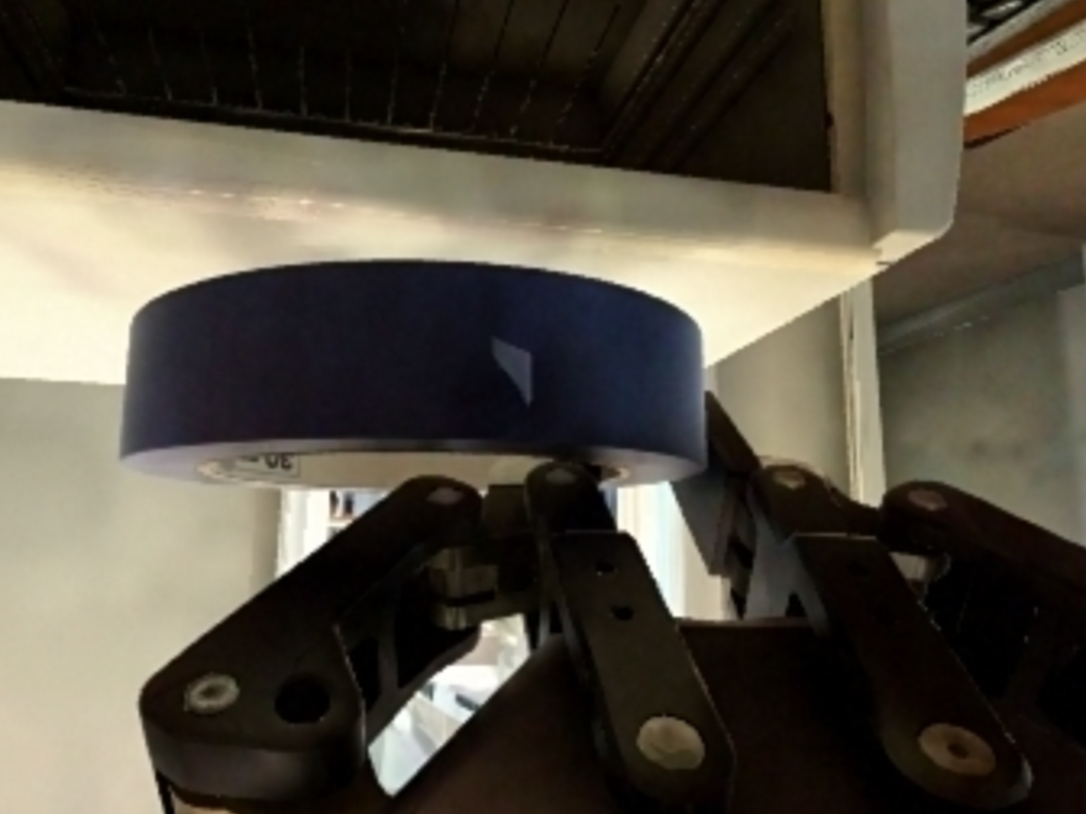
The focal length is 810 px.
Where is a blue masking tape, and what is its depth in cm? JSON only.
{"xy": [515, 373], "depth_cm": 9.8}
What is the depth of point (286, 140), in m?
0.18
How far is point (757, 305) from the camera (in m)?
0.25
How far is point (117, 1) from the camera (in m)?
0.38
